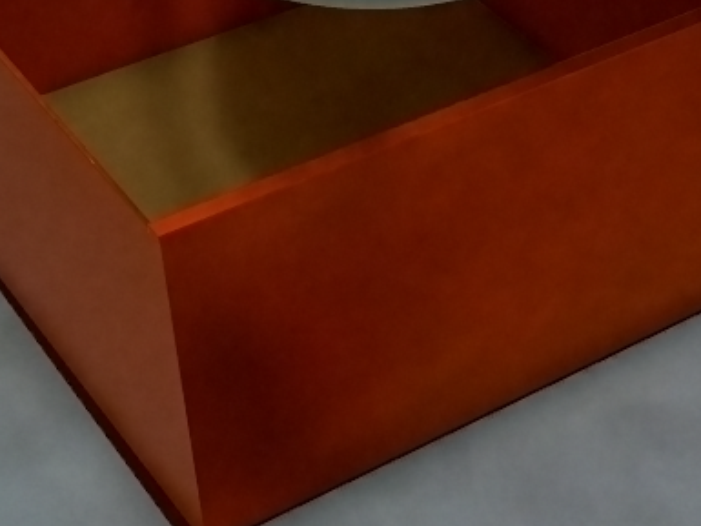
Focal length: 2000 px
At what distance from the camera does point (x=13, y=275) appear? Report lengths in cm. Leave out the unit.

56.8

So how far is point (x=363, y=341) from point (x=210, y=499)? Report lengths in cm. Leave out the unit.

5.3

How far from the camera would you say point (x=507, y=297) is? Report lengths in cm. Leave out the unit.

50.5

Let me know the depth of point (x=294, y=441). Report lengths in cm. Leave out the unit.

49.2

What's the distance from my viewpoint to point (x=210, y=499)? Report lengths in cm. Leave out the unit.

48.7

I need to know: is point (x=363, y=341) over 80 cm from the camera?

No.

